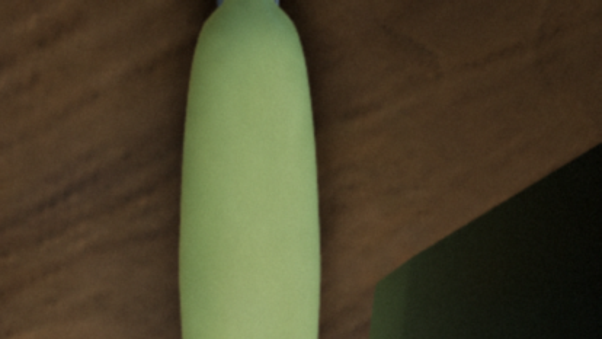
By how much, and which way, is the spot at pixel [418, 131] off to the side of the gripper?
right: 33 mm
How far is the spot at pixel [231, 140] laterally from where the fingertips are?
right: 6 mm
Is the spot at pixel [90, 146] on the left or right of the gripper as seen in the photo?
left
